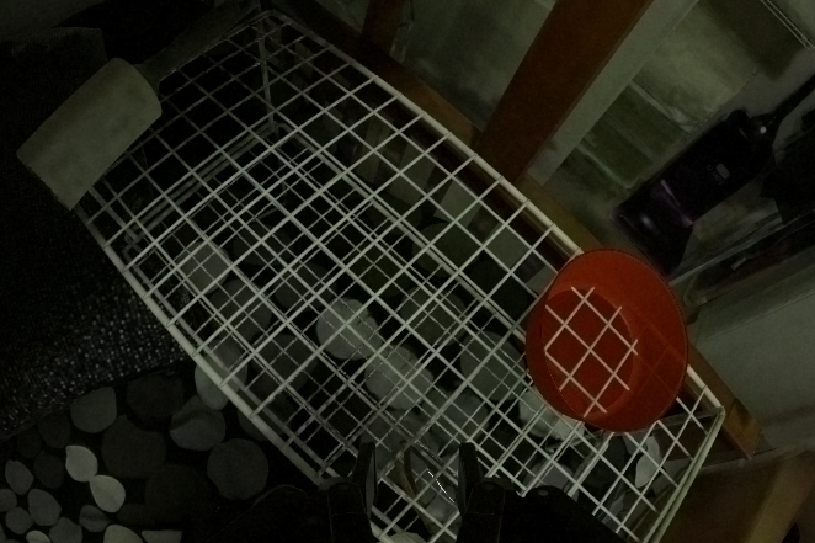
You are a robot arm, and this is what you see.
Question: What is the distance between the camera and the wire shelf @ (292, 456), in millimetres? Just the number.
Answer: 274

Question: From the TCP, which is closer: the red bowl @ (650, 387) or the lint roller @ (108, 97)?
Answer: red bowl

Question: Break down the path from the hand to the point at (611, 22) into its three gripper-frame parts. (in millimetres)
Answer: 186 to the right, 308 up and 240 forward

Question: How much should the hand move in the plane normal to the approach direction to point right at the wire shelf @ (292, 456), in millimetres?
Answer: 76 to the left and 32 down

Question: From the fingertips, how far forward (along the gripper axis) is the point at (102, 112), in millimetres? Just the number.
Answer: 85

